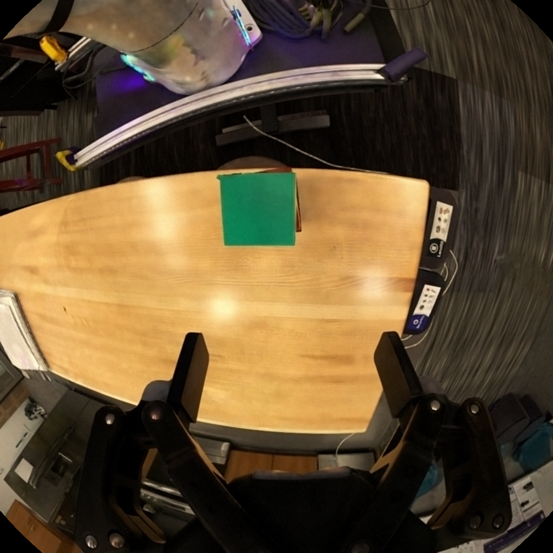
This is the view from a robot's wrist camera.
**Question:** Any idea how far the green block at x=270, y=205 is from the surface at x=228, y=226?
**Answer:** 2.9 cm

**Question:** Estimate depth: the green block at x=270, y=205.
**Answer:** 14.1 cm

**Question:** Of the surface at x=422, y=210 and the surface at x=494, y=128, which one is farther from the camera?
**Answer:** The surface at x=494, y=128

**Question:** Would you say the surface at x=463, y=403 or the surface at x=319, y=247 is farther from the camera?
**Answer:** The surface at x=319, y=247

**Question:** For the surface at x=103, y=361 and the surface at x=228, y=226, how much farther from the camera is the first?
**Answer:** 38.4 cm

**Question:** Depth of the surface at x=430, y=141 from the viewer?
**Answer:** 106.6 cm

